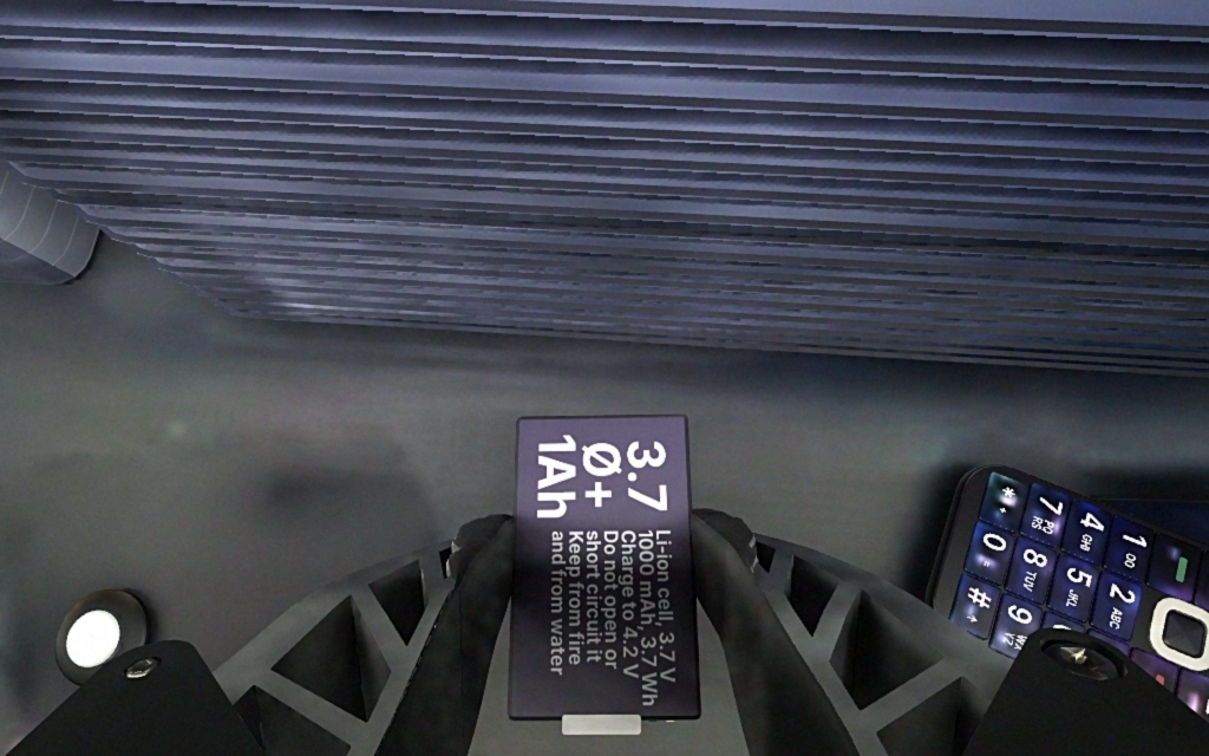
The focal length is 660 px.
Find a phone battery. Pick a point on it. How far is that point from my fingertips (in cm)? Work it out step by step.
Where the fingertips would meet: at (603, 553), depth ≈ 12.0 cm
Phone battery: at (593, 523), depth ≈ 11.7 cm
Forward = object depth - fingertip depth = 11.7 - 12.0 = -0.3 cm
Right of the fingertips ≈ -0.2 cm
Down from the fingertips ≈ -0.6 cm
Total distance = sqrt(forward^2 + right^2 + down^2) = sqrt((-0.3)^2 + (-0.2)^2 + (-0.6)^2) = 0.7 cm
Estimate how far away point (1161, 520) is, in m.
0.193
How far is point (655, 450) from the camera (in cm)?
12.0
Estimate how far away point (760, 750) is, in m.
0.080
